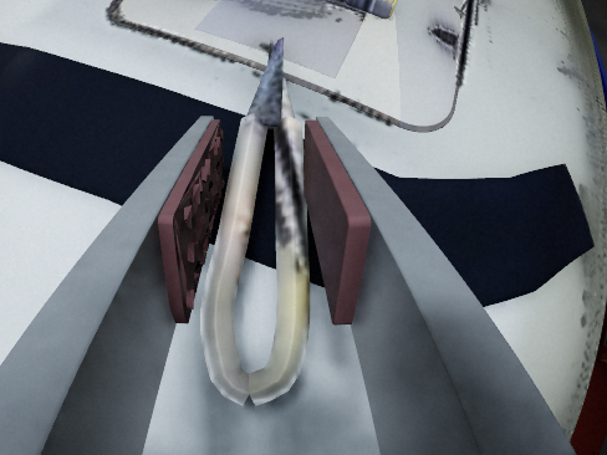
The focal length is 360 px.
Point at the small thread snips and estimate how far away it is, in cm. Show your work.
Position in the image: (290, 226)
Edge pixels: (220, 221), (307, 221)
Apparent size = 307 - 220 = 87 px
Real size ≈ 2.2 cm
Depth = focal length × real size / apparent size = 360 × 2.2 / 87 = 9.1 cm
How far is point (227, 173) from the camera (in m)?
0.122
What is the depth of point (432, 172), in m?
0.125
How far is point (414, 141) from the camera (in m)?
0.131
